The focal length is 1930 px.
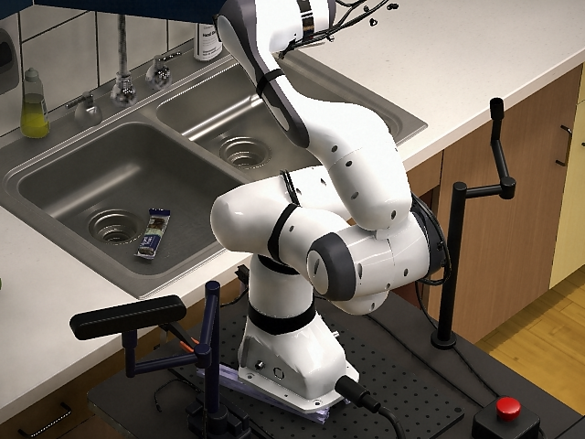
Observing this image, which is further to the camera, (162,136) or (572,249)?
(572,249)

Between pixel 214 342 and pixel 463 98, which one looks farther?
pixel 463 98

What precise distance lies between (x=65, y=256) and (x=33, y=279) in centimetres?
8.9

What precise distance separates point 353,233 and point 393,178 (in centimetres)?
10.9

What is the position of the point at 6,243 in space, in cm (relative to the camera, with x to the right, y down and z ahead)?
(-55.3, 4.7, 373.1)

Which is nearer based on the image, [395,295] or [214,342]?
[214,342]

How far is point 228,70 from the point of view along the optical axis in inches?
167.19

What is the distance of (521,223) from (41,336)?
1479mm

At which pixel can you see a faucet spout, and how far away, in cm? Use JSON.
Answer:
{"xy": [121, 48], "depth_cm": 402.6}

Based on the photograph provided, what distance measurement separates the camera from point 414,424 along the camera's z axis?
332.4 centimetres

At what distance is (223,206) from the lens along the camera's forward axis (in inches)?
123.47

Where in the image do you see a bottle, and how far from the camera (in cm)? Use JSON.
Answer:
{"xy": [34, 117], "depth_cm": 396.4}

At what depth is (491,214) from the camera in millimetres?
4458

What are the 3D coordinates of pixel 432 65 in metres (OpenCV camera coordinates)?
(0.311, -0.341, 4.272)

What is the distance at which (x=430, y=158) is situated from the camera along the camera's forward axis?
4.14 m

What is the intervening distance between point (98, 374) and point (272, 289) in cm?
51.4

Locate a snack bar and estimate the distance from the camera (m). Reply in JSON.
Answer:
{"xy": [157, 225], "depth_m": 3.970}

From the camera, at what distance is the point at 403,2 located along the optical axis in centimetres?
447.6

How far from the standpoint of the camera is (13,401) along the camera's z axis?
11.127ft

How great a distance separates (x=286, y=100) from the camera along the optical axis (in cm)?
286.8
